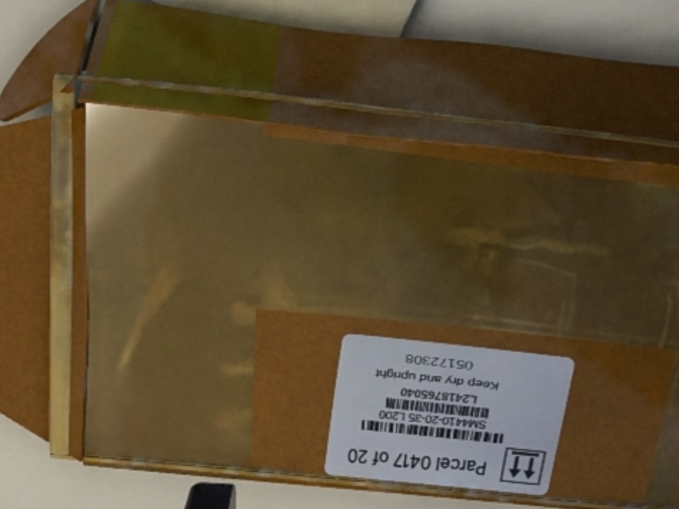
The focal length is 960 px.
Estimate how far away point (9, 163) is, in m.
0.296
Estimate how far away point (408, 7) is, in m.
0.311
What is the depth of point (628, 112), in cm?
30.0
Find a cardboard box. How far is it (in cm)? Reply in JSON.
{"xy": [430, 346], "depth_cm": 30.7}
